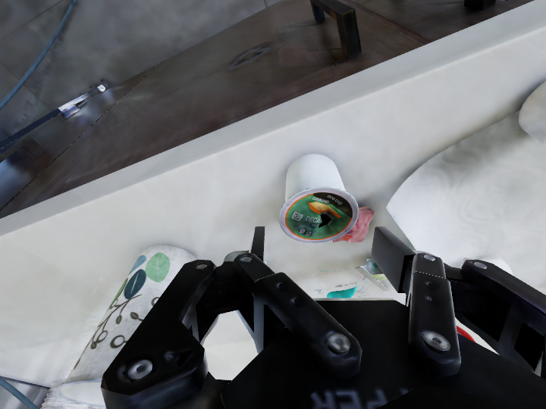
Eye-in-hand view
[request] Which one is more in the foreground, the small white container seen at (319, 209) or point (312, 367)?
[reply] Point (312, 367)
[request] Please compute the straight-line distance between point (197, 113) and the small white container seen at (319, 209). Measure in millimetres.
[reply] 214 millimetres
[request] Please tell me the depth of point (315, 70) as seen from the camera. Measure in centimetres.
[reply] 24.9 centimetres
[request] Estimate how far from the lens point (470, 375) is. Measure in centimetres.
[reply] 6.4 centimetres
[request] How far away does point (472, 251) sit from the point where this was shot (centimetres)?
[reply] 25.9 centimetres
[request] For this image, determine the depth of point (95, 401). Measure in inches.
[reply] 8.2 inches
